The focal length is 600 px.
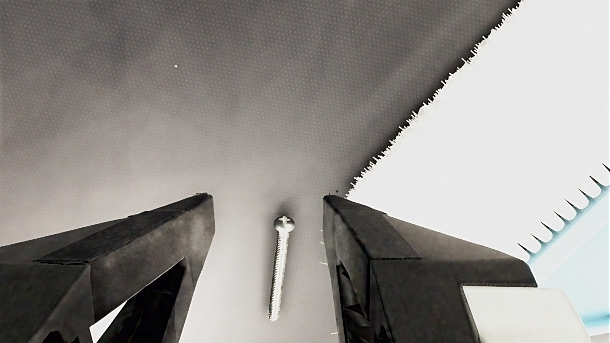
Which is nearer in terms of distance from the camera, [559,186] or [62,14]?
[62,14]

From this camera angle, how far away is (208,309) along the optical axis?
217 millimetres

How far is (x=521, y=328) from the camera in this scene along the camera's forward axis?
0.077 meters

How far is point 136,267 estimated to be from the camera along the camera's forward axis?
0.110 m

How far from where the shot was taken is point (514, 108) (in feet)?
0.598

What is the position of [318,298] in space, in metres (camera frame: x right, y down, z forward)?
(0.005, 0.046, 0.218)

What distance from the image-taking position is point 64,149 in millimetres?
186

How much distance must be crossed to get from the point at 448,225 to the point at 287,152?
0.059 m

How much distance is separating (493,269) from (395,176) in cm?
10.2

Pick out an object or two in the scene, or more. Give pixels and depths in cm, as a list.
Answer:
- silver screw (274,310): 21.3 cm

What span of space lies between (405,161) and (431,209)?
0.020m

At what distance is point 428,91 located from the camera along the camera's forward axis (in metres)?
0.185

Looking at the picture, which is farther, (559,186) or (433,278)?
(559,186)

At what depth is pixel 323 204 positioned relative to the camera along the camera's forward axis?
0.162 m

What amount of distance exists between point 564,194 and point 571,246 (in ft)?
0.064

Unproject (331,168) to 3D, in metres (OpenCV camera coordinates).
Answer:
(0.009, -0.001, 0.195)

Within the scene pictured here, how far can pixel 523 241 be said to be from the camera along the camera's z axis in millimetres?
203

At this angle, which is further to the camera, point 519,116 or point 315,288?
point 315,288
